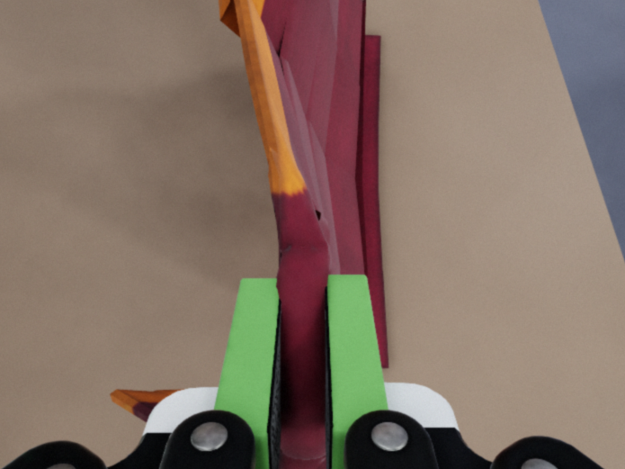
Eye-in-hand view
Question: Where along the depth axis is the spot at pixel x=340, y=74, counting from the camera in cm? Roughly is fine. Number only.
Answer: 38

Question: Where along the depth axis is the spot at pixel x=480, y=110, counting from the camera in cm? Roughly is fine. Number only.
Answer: 49

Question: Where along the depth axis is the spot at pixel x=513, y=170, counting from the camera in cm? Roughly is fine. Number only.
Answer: 49

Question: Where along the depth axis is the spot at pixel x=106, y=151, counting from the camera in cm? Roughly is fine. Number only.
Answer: 47

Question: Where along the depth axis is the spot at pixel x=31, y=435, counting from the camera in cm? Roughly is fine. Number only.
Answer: 44

